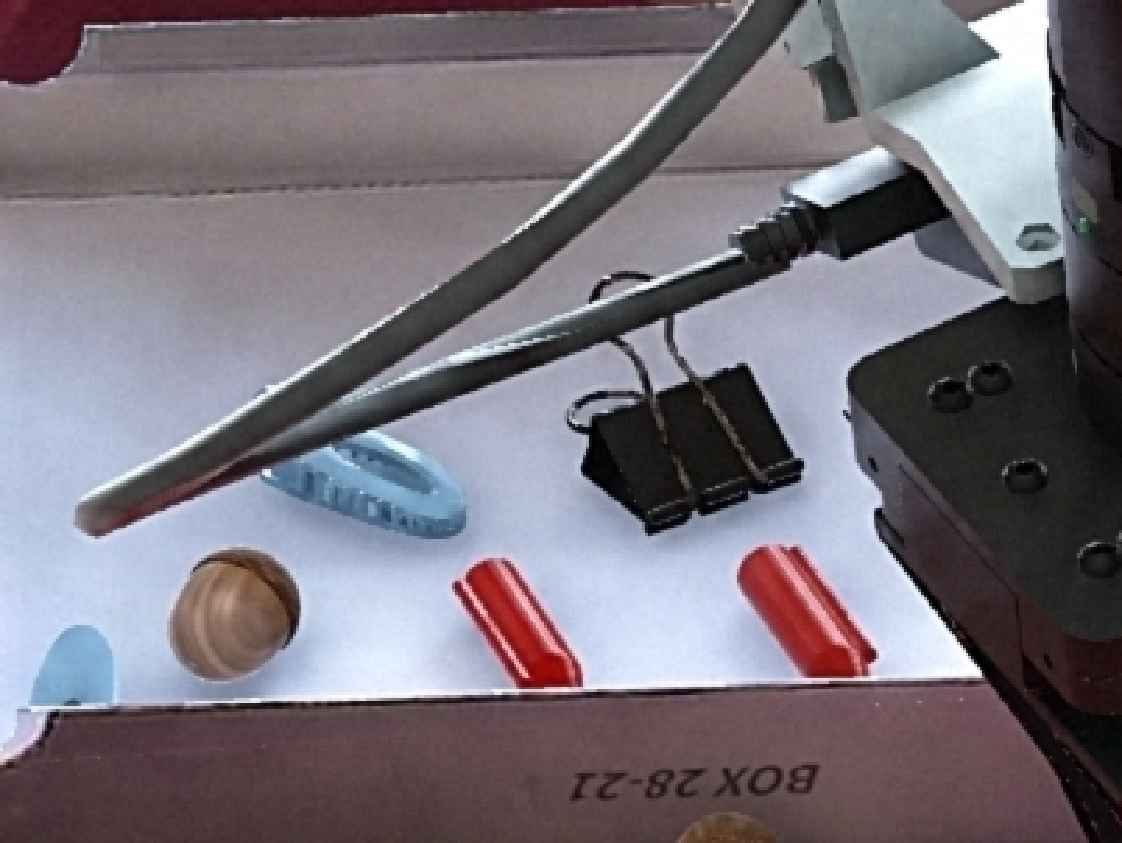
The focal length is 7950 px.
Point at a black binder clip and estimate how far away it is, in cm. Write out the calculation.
Position in the image: (674, 445)
Endpoints: (583, 456), (758, 390)
Size in pixels = √((758 − 583)² + (456 − 390)²) = 187 px
Real size ≈ 3.0 cm
Distance = focal length × real size ÷ size in pixels = 7950 × 3.0 ÷ 187 = 127.5 cm
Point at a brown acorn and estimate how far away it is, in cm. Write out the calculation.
Position in the image: (258, 621)
Endpoints: (196, 678), (272, 555)
Size in pixels = √((272 − 196)² + (678 − 555)²) = 145 px
Real size ≈ 2.2 cm
Distance = focal length × real size ÷ size in pixels = 7950 × 2.2 ÷ 145 = 120.6 cm
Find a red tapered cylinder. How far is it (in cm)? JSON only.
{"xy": [808, 632], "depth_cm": 121.8}
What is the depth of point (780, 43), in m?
1.07
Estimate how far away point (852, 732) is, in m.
1.18
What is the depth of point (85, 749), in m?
1.16
